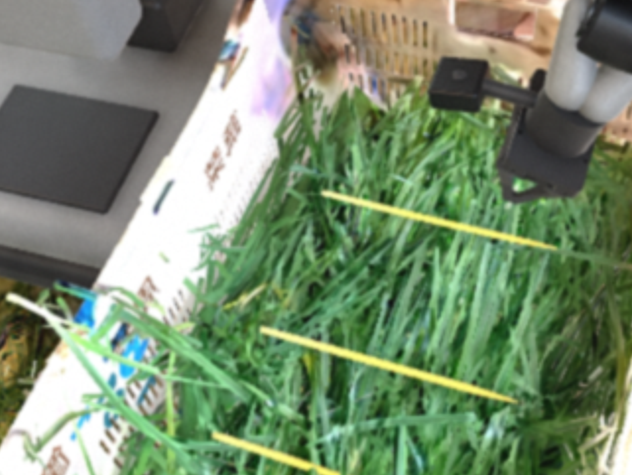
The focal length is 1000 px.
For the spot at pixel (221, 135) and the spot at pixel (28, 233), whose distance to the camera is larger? spot at pixel (28, 233)
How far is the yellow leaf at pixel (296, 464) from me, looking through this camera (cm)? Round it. 86
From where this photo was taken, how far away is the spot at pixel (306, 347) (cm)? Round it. 96
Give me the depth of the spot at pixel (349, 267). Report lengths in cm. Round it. 99
